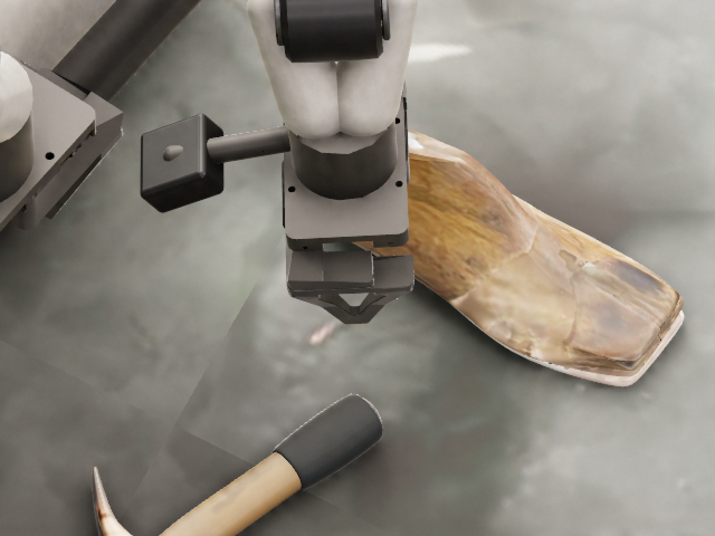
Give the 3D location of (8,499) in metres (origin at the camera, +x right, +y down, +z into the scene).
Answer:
(-0.203, 0.135, 1.818)

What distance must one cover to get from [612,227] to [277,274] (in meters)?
0.211

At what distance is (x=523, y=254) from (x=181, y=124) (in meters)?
0.281

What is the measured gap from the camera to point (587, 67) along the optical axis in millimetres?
2004

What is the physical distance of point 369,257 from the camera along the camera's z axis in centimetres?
166.2

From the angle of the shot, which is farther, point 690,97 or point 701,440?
point 690,97

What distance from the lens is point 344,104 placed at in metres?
1.606

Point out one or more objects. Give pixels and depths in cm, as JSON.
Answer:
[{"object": "hammer", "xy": [268, 481], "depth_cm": 180.6}]

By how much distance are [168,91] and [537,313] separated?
0.951 ft

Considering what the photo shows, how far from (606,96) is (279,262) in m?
0.244

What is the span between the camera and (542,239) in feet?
6.127

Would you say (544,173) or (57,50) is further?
(544,173)

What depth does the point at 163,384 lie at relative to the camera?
186.4 centimetres

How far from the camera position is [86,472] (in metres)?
1.830

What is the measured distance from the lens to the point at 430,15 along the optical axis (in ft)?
6.630

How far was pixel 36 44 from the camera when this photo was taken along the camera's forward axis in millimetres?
1799

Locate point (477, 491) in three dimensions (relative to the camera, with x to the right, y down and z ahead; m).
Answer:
(0.070, 0.131, 1.834)
